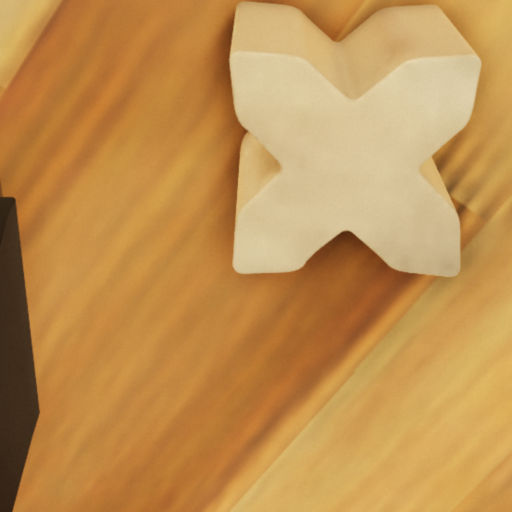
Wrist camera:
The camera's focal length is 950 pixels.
Q1. Does aligning the hand with the spot at (202, 182) involve moving right?
A1. no

Q2. Where does the spot at (471, 200) sit, left or right, with respect to the gripper?
A2. right

Q3. Estimate depth: the beige block.
A3. about 9.3 cm

Q4. How far must the jaws travel forward to reach the level of the spot at (292, 221)?
A4. about 1.8 cm

Q5. What vertical offset, in the gripper frame, lies between the beige block and the gripper's approach axis?
A5. 1.6 cm up

